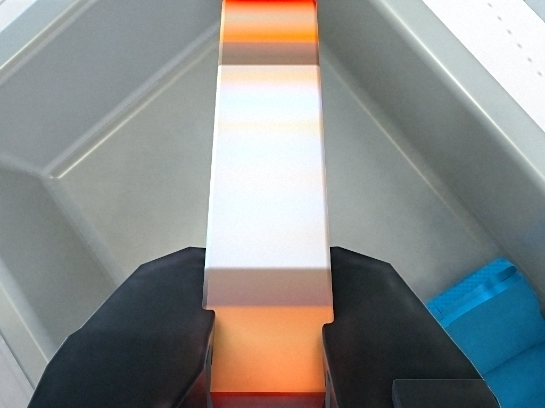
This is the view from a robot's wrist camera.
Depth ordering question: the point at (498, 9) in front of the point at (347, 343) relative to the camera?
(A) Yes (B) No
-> B
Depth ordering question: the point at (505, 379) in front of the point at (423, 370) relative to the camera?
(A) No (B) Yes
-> A
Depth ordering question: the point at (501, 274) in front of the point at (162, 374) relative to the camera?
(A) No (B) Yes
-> A
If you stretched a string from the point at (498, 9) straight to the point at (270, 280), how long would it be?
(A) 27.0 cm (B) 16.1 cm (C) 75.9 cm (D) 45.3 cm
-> B
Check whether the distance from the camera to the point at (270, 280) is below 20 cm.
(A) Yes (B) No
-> A
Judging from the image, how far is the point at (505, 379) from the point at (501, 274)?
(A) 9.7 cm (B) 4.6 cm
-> B
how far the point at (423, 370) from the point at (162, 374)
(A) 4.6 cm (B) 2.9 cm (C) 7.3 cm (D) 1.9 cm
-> B
